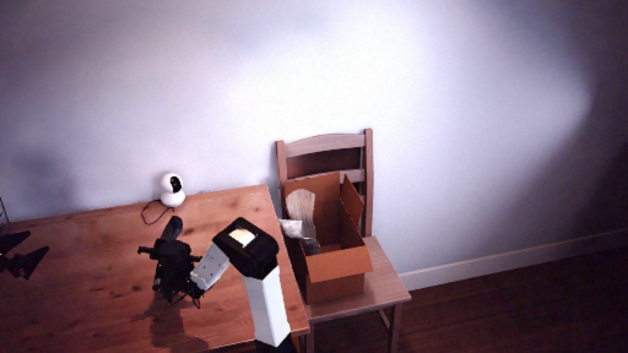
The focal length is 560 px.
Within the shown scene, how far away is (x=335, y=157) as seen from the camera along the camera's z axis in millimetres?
2176

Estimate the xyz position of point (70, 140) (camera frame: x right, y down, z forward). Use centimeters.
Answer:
(-81.0, -12.0, 186.0)

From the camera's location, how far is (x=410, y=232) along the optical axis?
2499 mm

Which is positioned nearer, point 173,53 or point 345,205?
point 173,53

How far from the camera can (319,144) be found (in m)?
2.106

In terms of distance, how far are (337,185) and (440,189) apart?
20.98 inches

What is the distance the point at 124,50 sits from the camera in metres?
1.756

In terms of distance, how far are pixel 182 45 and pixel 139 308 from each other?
825 mm

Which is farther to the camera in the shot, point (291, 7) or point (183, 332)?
point (291, 7)

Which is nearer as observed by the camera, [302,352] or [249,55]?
[249,55]

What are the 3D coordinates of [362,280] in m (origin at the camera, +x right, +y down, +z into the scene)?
(0.174, 0.372, 2.008)

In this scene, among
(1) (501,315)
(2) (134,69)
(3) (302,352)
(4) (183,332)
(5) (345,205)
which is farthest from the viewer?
(1) (501,315)

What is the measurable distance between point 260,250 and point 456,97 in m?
1.310

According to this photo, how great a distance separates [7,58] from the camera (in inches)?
66.00

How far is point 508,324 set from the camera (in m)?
2.496

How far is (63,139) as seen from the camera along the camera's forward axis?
72.87 inches

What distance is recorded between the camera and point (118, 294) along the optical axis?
64.19 inches

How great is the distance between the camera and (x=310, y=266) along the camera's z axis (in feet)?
6.126

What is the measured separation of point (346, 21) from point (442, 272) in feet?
4.430

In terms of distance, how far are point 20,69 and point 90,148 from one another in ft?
1.087

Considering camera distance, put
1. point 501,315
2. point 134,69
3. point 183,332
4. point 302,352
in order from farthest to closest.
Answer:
point 501,315 → point 302,352 → point 134,69 → point 183,332

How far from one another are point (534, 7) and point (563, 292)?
136.8 centimetres

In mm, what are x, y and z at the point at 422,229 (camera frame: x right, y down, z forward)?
(488, 240, 2512)
